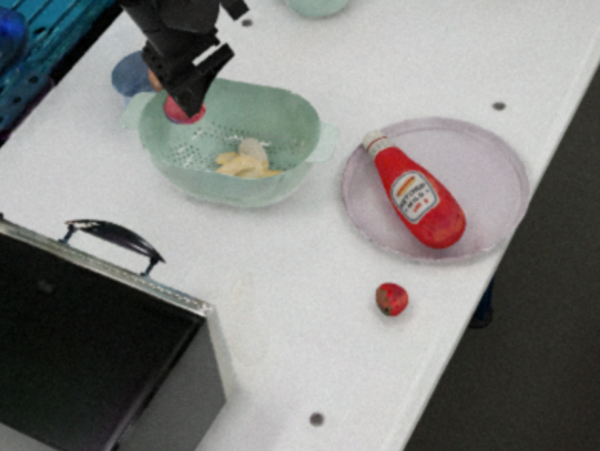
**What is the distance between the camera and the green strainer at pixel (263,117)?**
Estimated at 1.61 m.

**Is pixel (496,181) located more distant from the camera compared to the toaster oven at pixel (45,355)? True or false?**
True

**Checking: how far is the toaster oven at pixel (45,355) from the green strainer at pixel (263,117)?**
Roughly 0.57 m in a straight line.

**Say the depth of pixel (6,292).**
The depth is 1.24 m.

